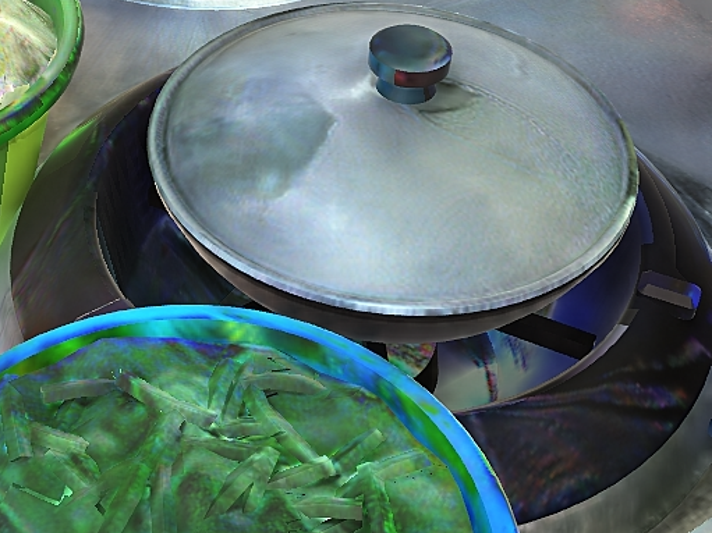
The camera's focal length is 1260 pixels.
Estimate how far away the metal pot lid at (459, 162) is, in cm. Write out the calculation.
Physical span ≈ 24.6 cm
Endpoints: (147, 142), (638, 175)
Span in the image = √((638 - 147)² + (175 - 142)²) = 492 px
Depth = focal length · physical span / span in the image = 1260 · 24.6 / 492 = 63.0 cm
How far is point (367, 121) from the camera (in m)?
0.609
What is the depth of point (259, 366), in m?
0.511
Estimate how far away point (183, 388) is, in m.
0.494
